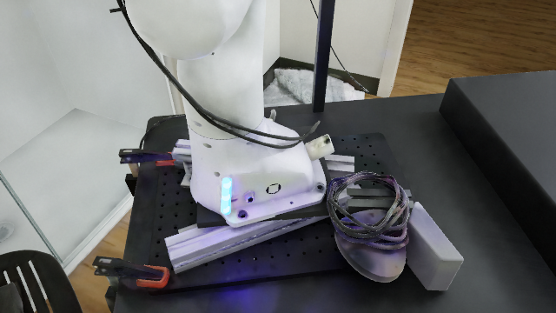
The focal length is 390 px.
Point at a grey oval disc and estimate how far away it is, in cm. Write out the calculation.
Location: (363, 261)
Edges: (340, 252), (403, 267)
Size in pixels = √((403 − 340)² + (267 − 252)²) = 65 px
Physical size ≈ 8.9 cm
Distance = focal length × physical size ÷ size in pixels = 390 × 8.9 ÷ 65 = 53.4 cm
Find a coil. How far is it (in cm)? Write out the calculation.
Location: (338, 225)
Edges: (327, 208), (409, 211)
Size in pixels = √((409 − 327)² + (211 − 208)²) = 82 px
Physical size ≈ 12.2 cm
Distance = focal length × physical size ÷ size in pixels = 390 × 12.2 ÷ 82 = 58.0 cm
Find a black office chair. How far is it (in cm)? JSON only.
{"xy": [48, 275], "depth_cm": 86.7}
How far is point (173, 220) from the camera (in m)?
0.659
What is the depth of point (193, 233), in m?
0.586
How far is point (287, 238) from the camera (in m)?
0.632
